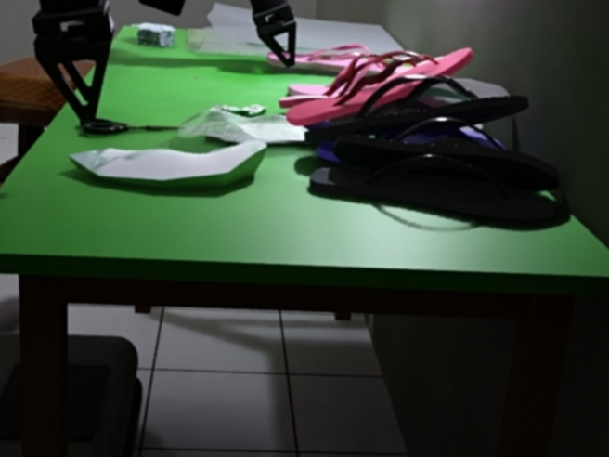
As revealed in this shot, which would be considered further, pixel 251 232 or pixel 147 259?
pixel 251 232

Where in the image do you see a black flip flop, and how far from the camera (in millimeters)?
[514,167], 921 millimeters

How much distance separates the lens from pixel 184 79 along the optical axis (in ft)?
4.60

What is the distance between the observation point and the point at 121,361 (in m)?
1.47

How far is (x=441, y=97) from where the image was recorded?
1.12m

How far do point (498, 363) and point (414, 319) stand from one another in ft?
1.53

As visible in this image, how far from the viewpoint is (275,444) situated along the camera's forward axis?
5.298 feet

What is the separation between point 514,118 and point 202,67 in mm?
612

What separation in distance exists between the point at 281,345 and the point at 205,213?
1147 mm

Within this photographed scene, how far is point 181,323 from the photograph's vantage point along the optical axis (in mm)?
2010

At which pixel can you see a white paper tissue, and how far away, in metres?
(241, 161), 0.918 metres

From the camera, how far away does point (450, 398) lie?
4.446 feet

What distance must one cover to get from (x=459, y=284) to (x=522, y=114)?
1.262 ft

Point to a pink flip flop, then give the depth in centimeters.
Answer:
[321, 62], 150.7 centimeters

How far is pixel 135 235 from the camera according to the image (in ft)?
2.54

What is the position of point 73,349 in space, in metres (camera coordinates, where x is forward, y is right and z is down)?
(1.485, -0.383, 0.200)

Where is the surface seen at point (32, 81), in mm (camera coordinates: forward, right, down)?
(2062, -644, -347)

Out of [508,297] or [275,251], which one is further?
[508,297]

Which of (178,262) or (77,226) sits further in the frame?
(77,226)

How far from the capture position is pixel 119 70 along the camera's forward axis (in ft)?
4.71
